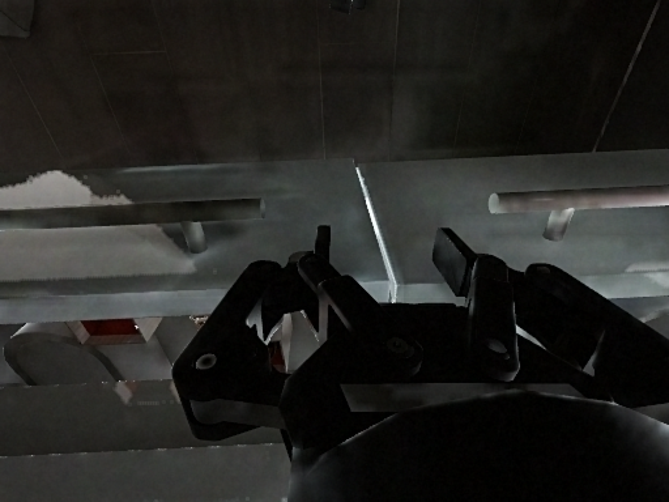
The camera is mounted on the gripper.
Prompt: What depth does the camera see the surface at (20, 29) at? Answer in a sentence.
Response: The surface at (20, 29) appears at a camera distance of 714 mm.

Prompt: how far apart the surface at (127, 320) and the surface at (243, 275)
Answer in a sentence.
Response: The actual distance between the surface at (127, 320) and the surface at (243, 275) is close to 328 mm.

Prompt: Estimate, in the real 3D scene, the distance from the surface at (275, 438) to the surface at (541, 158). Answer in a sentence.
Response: The direct distance between the surface at (275, 438) and the surface at (541, 158) works out to 409 mm.

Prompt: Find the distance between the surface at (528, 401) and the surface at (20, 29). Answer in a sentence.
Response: The surface at (528, 401) and the surface at (20, 29) sit about 1181 mm from each other.

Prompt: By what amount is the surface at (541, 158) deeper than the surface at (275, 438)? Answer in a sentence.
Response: The depth gap between the surface at (275, 438) and the farther surface at (541, 158) is 85 mm.

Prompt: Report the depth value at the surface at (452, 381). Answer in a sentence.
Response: The depth of the surface at (452, 381) is 73 mm.

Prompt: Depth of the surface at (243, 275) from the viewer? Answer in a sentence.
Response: From the viewpoint of this photo, the surface at (243, 275) is 111 mm away.

